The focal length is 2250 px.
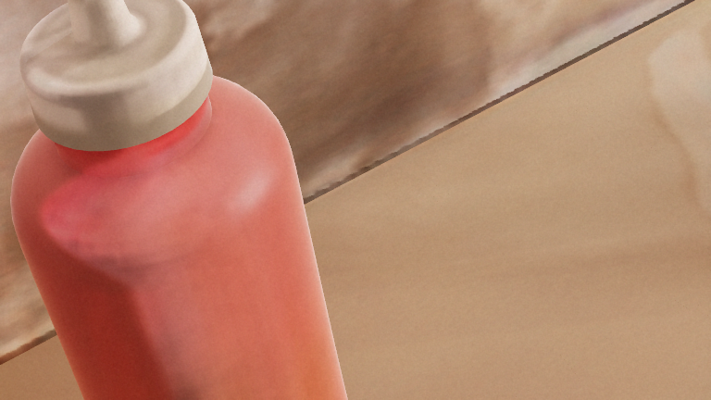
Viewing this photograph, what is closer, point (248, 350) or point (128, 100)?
point (128, 100)

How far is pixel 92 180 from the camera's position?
0.524 meters

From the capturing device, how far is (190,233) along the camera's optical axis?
519 millimetres

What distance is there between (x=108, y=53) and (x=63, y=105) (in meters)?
0.016

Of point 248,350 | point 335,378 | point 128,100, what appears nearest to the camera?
point 128,100

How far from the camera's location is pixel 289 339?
1.815ft

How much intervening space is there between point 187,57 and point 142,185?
0.032 m

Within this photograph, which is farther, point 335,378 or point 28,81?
point 335,378

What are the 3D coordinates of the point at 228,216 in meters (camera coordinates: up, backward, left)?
(-0.004, -0.522, 0.030)

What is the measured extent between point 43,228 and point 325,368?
8.8cm

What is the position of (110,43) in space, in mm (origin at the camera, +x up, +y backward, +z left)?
(36, -512, 56)

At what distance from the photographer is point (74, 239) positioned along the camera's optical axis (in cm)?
52.2

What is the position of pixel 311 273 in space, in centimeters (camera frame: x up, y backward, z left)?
(-1.8, -55.9, 1.1)

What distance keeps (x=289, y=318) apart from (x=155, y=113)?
70 mm

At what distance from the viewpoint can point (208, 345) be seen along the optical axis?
538mm

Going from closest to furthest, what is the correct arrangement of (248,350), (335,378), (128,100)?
(128,100) → (248,350) → (335,378)

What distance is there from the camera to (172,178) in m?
0.521

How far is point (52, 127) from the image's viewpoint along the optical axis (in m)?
0.516

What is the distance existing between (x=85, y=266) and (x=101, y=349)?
0.029 metres

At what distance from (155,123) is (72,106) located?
19 millimetres

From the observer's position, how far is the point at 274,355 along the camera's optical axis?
55.1cm

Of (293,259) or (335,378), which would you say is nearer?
(293,259)

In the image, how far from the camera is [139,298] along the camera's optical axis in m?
0.525
